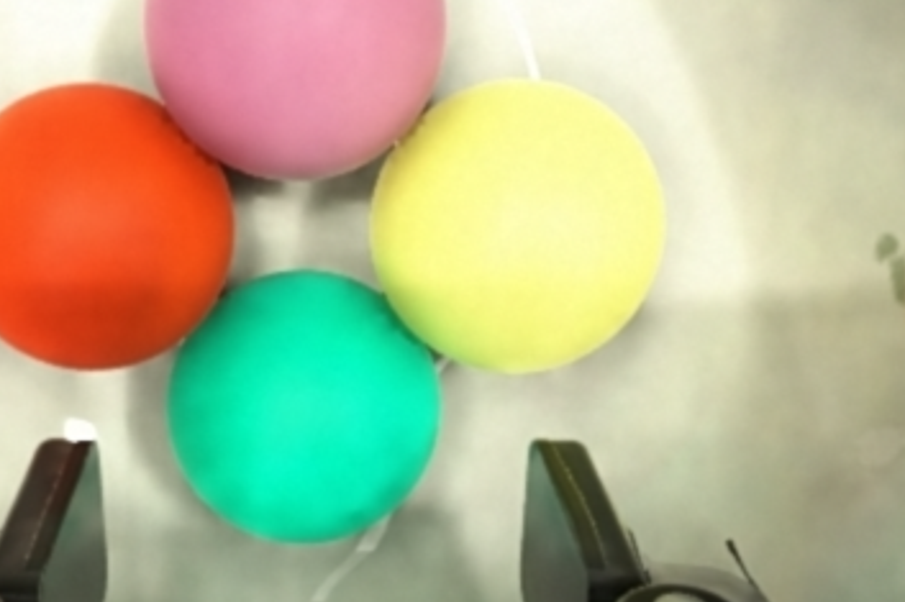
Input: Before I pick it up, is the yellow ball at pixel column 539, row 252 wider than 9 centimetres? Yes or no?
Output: No
